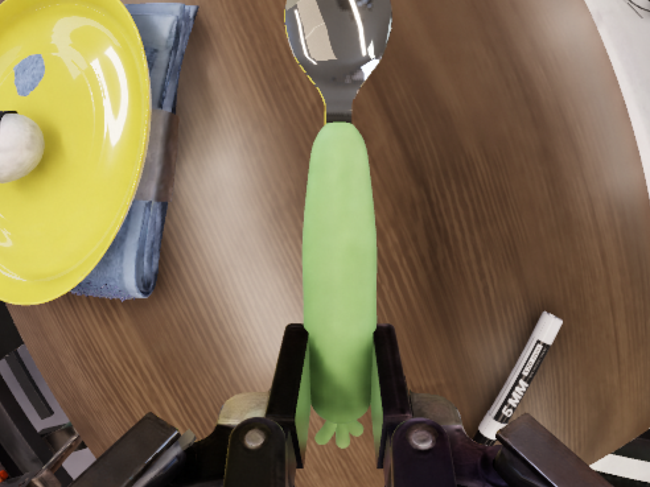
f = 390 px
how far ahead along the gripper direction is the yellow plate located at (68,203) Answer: About 74 millimeters, forward only.
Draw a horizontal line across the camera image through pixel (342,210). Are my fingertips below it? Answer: Yes.
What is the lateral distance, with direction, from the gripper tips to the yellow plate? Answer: Close to 145 millimeters left.
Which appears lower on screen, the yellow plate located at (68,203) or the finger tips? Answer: In the photo, the finger tips appear lower than the yellow plate located at (68,203).
